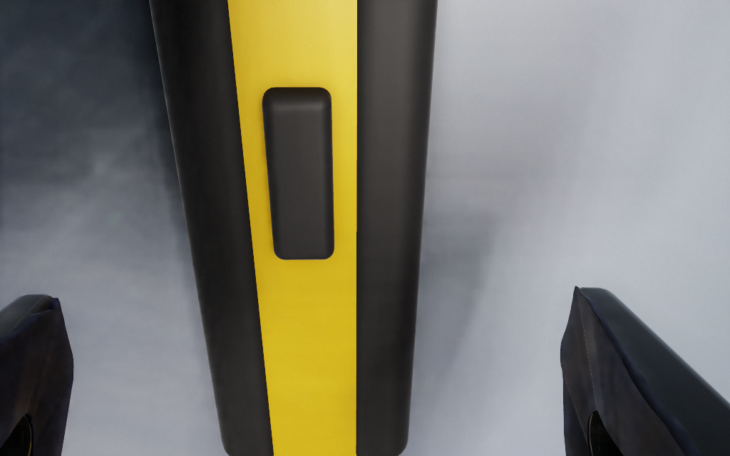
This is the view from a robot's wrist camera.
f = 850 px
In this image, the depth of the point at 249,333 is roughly 12.3 centimetres.
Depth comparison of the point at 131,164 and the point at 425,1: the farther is the point at 131,164.
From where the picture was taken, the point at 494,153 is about 12.7 centimetres away.
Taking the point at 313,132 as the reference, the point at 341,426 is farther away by 4.0 centimetres.
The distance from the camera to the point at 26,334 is 9.1 centimetres.
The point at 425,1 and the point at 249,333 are 5.6 centimetres apart.
